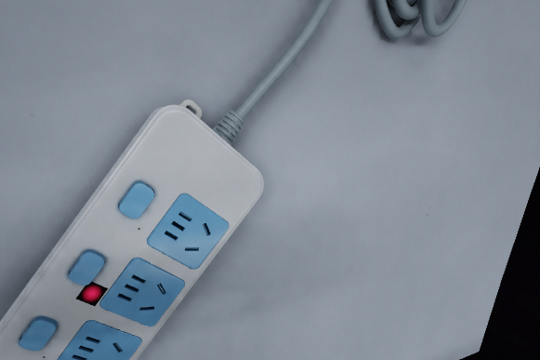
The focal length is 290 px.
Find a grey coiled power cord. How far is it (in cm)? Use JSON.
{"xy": [401, 6], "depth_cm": 18.1}
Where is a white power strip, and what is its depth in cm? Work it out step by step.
Location: (149, 268)
Opposite edges: (75, 217), (183, 297)
Apparent size = sqrt((183 - 75)**2 + (297 - 217)**2) = 134 px
Actual size ~ 7.2 cm
Depth = focal length * actual size / apparent size = 290 * 7.2 / 134 = 15.6 cm
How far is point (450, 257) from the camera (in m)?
0.307
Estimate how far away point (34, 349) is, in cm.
15.0
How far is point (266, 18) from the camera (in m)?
0.168
